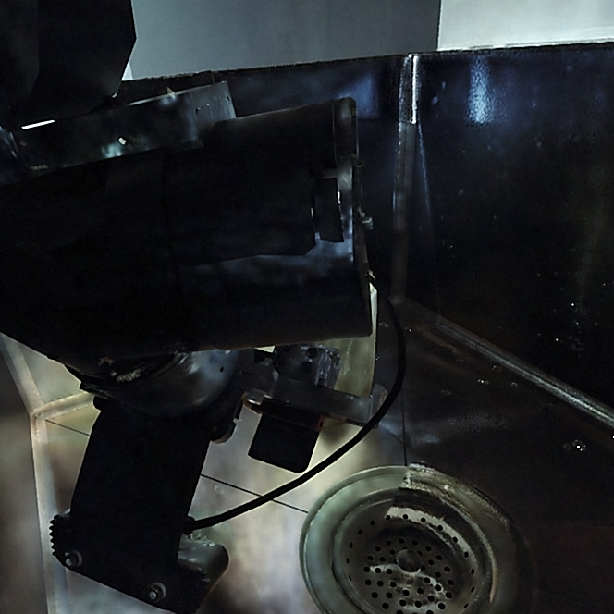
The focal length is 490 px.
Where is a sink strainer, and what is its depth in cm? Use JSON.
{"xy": [439, 571], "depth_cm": 26.4}
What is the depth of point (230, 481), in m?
0.299
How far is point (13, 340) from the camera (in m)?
0.334
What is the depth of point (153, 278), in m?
0.111
